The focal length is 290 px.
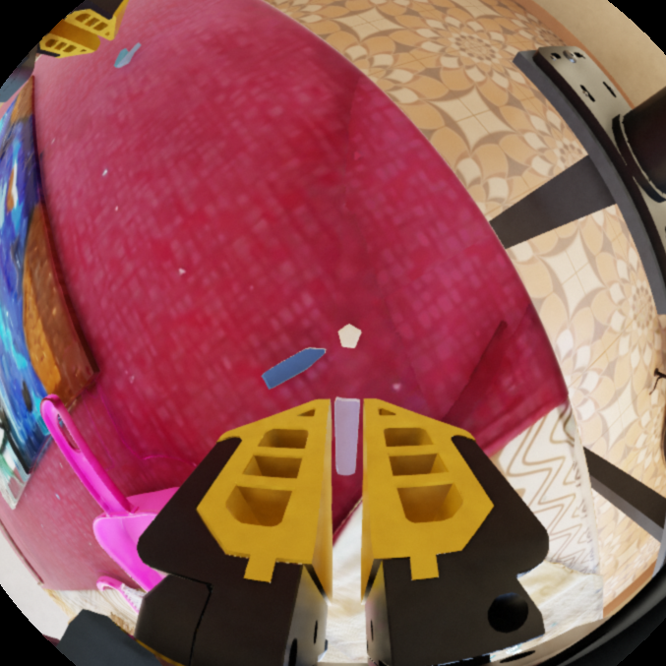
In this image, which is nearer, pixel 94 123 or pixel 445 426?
pixel 445 426

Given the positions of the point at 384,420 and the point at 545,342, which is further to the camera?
the point at 545,342

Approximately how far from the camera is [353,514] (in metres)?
0.13

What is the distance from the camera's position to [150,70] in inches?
5.04

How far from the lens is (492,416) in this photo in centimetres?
12.7

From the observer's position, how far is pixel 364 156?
0.12 meters

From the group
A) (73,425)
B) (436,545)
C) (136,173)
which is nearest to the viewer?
(436,545)

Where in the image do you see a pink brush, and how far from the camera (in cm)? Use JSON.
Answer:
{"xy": [136, 594], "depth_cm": 15.0}

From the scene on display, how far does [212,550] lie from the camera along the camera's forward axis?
0.03 meters

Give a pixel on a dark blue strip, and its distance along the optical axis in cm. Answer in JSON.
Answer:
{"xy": [303, 357], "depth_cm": 12.7}

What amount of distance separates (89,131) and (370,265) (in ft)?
0.81

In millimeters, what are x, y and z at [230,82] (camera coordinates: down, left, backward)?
(-152, 64, -125)

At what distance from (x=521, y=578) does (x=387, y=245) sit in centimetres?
24.9

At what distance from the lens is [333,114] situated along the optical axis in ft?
0.41

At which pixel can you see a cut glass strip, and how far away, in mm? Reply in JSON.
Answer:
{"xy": [348, 413], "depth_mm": 88}

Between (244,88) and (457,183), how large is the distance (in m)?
0.13

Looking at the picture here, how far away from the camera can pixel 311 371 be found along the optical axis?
132mm

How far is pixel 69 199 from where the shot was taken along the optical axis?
0.452 feet

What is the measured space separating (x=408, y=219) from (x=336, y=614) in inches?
9.67

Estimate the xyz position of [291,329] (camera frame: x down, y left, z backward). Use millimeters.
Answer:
(-2, 19, -131)
